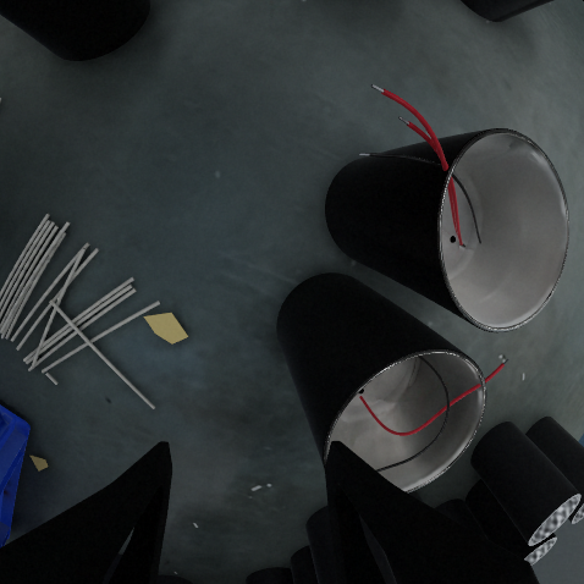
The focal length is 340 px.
Checking: how far is the black container seen at x=367, y=378 from my camera right now?
135 millimeters
Camera distance of the spot at pixel x=106, y=343?
263 millimeters
Is the spot at pixel x=357, y=469 in front of the black cylinder seen at x=503, y=466, as seen from the camera?
yes
I'd like to know which is nearer the camera: the spot at pixel x=512, y=389 or the spot at pixel x=268, y=444.
the spot at pixel x=268, y=444
Is the spot at pixel x=452, y=503 or the spot at pixel x=368, y=17 the nearer one?
the spot at pixel x=368, y=17
Depth estimate for the spot at pixel x=486, y=288, please.
184 millimeters
distance from the black cylinder seen at x=503, y=466 to the black container seen at x=367, y=378?
358 millimeters
Let me check the distance from the spot at pixel x=357, y=469 to the spot at pixel x=268, y=444.
269 millimeters
